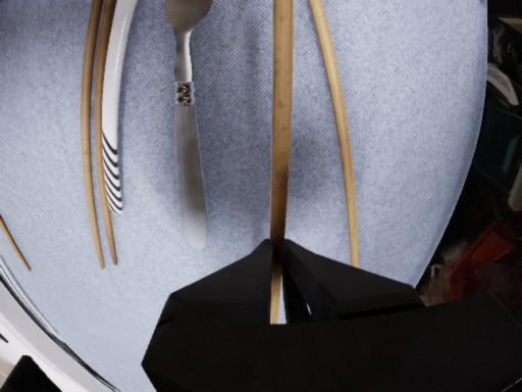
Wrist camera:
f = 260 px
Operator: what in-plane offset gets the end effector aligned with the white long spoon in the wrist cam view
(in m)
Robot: 0.091 m to the left and 0.057 m up
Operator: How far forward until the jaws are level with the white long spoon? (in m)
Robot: 0.024 m
